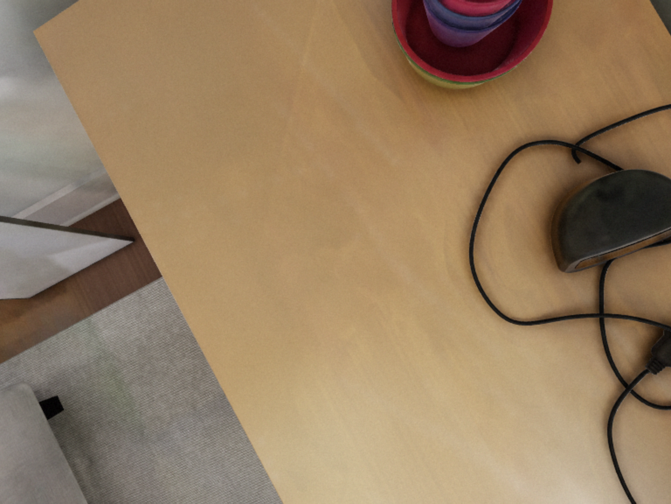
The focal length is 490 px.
Input: If I'm looking through this camera, how far away is the small black alarm clock @ column 578, row 233? Answer in a sentence.
Output: The small black alarm clock @ column 578, row 233 sits 38.2 centimetres from the camera.
Input: distance from camera to the purple stacking cup @ column 436, row 25? Answer in a sentence.
Output: From the viewpoint of this photo, the purple stacking cup @ column 436, row 25 is 37.7 centimetres away.
Input: I want the one farther from the camera, point column 606, row 3 or point column 21, row 260. Answer in a sentence.
Output: In terms of distance to the camera, between point column 606, row 3 and point column 21, row 260 the larger belongs to point column 21, row 260.
Input: How far is point column 252, row 491 from me, looking through this camera? Tell me briefly.
Output: The depth of point column 252, row 491 is 122.6 centimetres.
Input: What distance separates point column 439, row 45 from the camera? Answer in a sentence.
Output: The distance between the camera and point column 439, row 45 comes out to 41.9 centimetres.
Input: Depth to point column 238, row 255, please. Answer in a sentence.
Output: The distance between the lens and point column 238, row 255 is 44.8 centimetres.
Input: Depth to point column 40, row 279, please. Answer in a sentence.
Output: Along the camera's viewing axis, point column 40, row 279 is 119.6 centimetres out.
Input: Let me know the depth of point column 65, row 463. Answer in a sentence.
Output: Point column 65, row 463 appears at a camera distance of 112.5 centimetres.
